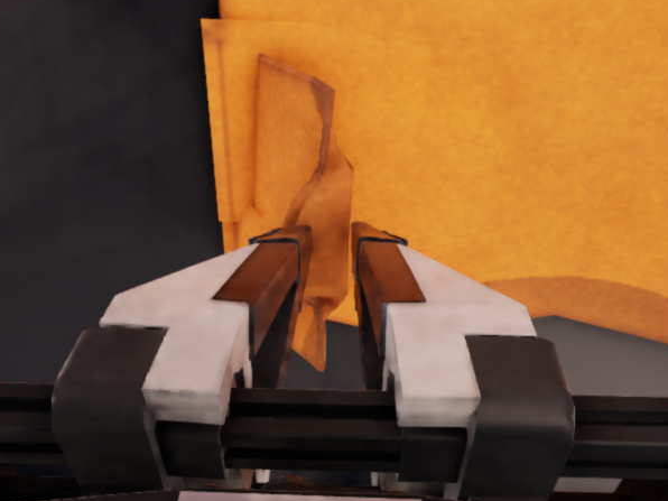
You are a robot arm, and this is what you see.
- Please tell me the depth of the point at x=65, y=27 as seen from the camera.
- 0.200 metres.
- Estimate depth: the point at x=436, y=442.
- 0.082 metres from the camera.
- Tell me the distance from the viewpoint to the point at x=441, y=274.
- 0.110 metres.
